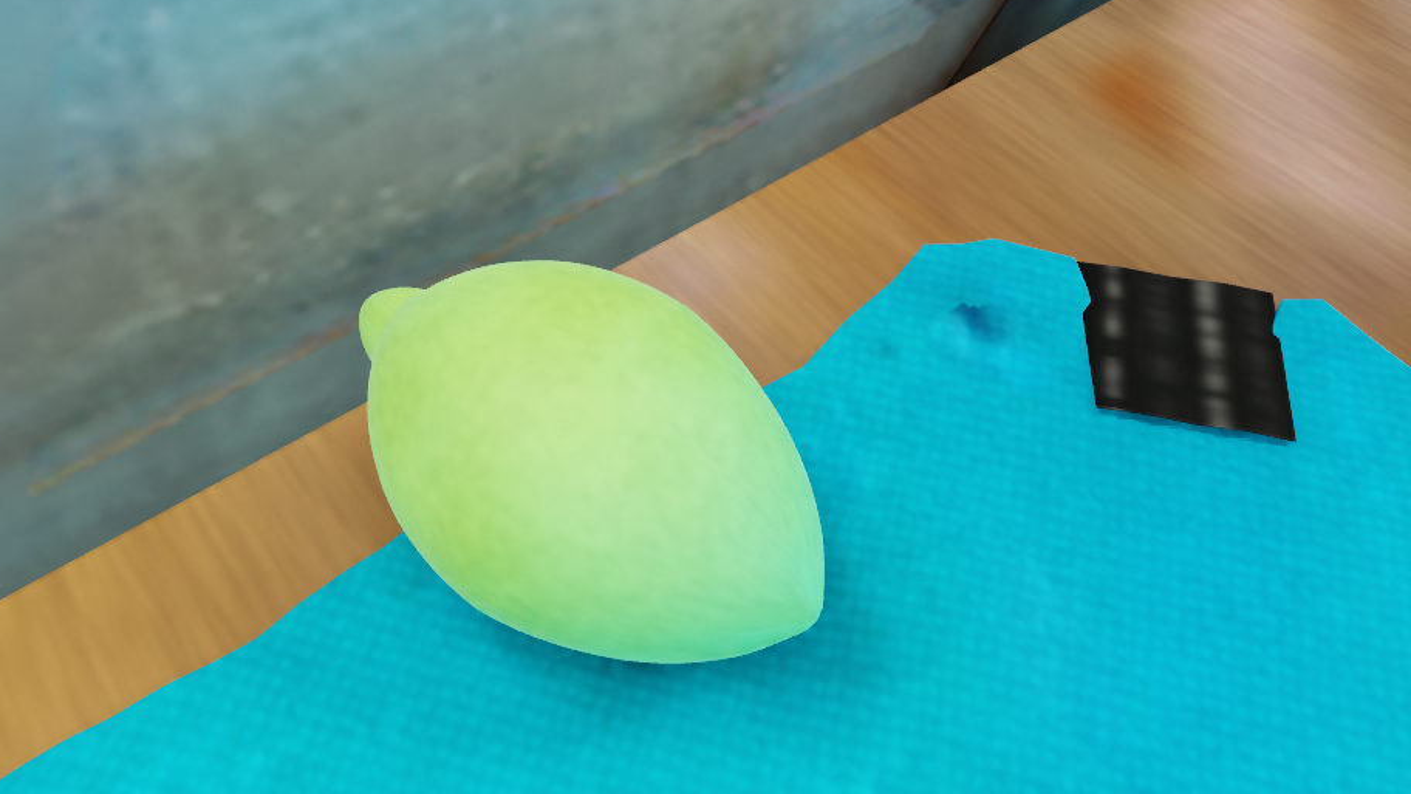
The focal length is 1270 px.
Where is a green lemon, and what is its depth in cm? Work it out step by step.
Location: (616, 454)
Opposite edges: (380, 482), (795, 444)
Size in the image = sqrt((795 - 380)^2 + (482 - 444)^2) = 417 px
Physical size ≈ 5.1 cm
Depth = focal length * physical size / size in the image = 1270 * 5.1 / 417 = 15.5 cm
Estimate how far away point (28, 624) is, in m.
0.181
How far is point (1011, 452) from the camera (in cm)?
19.7
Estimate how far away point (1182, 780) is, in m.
0.164
